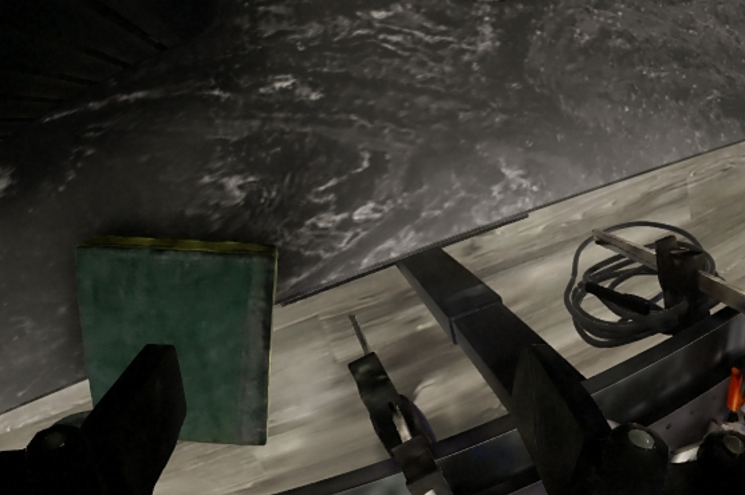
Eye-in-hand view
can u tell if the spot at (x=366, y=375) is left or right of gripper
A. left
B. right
B
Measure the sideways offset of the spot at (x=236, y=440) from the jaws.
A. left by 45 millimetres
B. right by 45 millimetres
A
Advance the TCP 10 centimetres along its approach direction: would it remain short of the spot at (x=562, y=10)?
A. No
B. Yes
A
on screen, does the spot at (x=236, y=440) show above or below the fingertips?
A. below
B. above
A
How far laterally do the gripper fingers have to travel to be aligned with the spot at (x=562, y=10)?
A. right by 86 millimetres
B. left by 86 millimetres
A
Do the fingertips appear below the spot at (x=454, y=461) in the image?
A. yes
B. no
B
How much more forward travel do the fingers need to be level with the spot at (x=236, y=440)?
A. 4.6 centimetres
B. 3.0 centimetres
B
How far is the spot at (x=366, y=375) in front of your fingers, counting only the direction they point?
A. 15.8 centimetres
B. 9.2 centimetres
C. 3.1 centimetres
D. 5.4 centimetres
A
